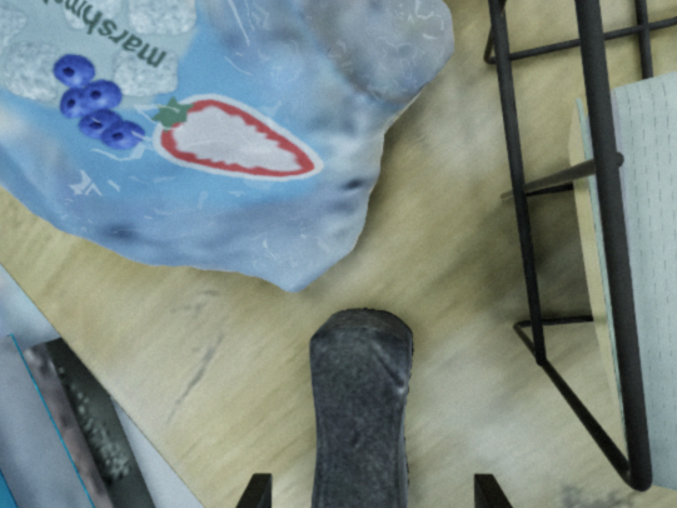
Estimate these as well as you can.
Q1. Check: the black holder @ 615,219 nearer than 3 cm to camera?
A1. No.

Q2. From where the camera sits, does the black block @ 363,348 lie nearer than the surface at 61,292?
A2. Yes.

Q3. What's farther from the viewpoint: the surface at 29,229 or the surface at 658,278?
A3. surface at 29,229

